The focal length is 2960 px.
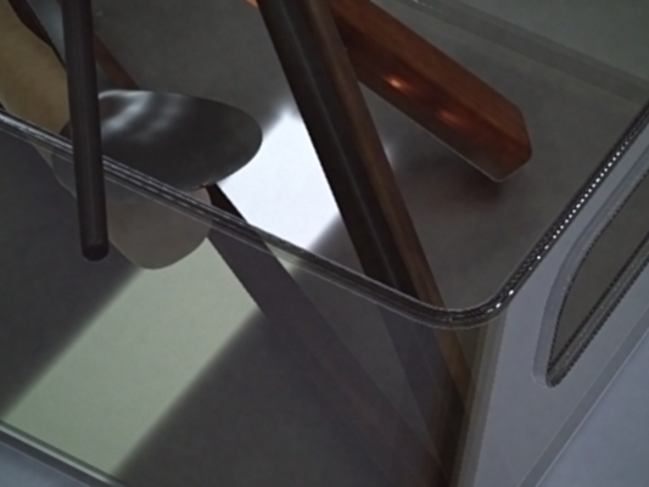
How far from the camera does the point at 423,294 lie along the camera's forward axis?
1.666 feet

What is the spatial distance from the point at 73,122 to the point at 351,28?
9.4 centimetres

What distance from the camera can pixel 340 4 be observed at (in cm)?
53.6

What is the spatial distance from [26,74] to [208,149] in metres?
0.05

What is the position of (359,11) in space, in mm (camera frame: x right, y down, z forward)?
(6, -42, 541)

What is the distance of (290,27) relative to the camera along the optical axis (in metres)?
0.51

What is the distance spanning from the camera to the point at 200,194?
1.760 ft

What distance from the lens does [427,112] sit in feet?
1.81

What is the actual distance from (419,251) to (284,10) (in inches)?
1.88

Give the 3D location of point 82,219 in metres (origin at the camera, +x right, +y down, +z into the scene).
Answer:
(-0.036, -0.004, 0.439)

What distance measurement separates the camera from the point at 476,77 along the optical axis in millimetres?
566

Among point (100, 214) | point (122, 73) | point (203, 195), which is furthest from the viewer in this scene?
point (122, 73)

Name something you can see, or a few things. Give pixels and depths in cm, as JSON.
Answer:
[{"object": "knife", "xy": [420, 77], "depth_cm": 54.6}]

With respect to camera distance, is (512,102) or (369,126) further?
(512,102)

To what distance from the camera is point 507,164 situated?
565mm

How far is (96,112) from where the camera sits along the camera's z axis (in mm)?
455

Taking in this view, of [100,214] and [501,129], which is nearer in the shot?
[100,214]
